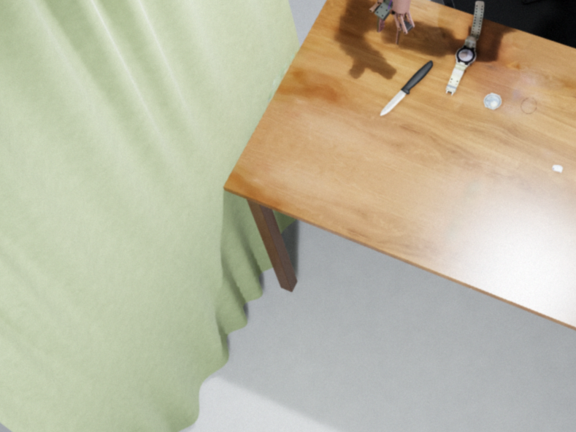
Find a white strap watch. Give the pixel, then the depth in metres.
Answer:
(467, 56), 3.139 metres

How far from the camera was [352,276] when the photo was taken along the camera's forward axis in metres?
3.747

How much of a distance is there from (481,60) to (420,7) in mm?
231

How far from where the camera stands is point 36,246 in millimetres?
2364

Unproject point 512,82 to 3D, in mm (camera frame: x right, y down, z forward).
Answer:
(568, -337, 3108)

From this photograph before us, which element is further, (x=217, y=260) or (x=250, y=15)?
(x=217, y=260)

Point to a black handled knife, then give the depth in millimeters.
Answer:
(401, 95), 3131 millimeters

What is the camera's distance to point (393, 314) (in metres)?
3.677

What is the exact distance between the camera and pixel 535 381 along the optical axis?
139.11 inches

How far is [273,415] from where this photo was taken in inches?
141.63

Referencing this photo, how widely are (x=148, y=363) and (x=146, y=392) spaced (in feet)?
0.410

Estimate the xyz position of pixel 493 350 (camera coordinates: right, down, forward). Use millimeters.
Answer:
(599, 394, 3589)

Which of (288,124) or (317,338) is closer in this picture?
(288,124)

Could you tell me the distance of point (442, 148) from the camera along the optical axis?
305.8 centimetres

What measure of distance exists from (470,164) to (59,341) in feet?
3.624

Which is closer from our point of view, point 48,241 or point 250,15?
point 48,241

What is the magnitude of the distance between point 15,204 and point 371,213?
41.50 inches

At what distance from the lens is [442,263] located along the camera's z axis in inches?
115.36

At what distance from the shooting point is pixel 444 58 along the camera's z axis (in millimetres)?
3166
